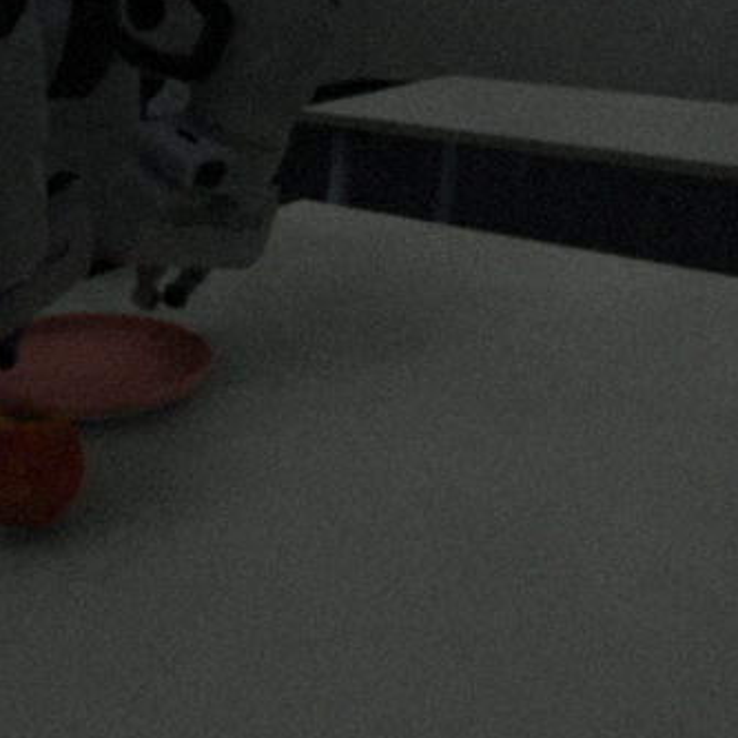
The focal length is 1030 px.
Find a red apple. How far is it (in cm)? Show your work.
Position in the image: (27, 446)
Edge pixels: (22, 403), (22, 529)
Span in the image = 529 - 403 = 126 px
Physical span ≈ 7.7 cm
Depth = focal length · physical span / span in the image = 1030 · 7.7 / 126 = 62.9 cm
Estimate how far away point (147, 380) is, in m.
0.83
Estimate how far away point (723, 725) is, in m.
0.49
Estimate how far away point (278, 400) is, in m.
0.81
